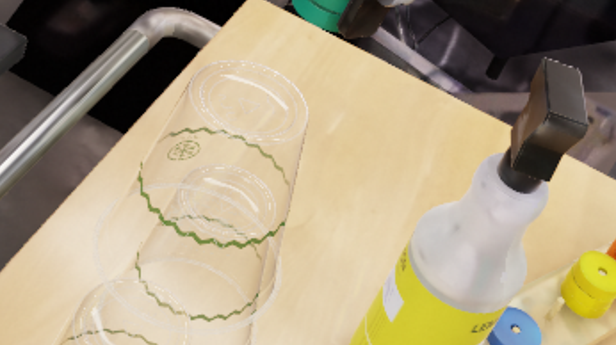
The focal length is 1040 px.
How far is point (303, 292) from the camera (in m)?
0.673
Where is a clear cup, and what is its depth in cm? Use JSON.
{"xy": [235, 189], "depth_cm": 45.0}
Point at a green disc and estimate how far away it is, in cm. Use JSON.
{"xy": [305, 4], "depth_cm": 48.0}
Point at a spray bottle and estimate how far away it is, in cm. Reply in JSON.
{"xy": [445, 317], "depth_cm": 56.9}
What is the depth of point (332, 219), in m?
0.733
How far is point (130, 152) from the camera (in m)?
0.706
